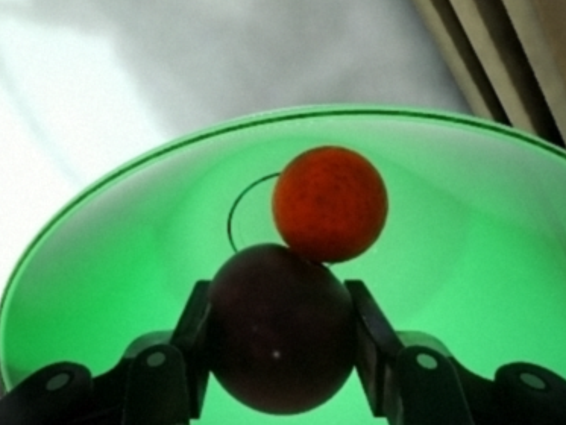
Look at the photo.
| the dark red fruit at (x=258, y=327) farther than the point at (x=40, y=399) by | 3 cm. |
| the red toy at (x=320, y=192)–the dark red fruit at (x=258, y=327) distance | 4 cm. |
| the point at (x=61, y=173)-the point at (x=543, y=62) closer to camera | The point at (x=543, y=62). |
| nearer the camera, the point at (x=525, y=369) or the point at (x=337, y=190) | The point at (x=525, y=369). |
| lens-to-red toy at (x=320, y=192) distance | 9 cm. |
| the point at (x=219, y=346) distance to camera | 9 cm. |
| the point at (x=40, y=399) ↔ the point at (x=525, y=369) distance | 10 cm. |
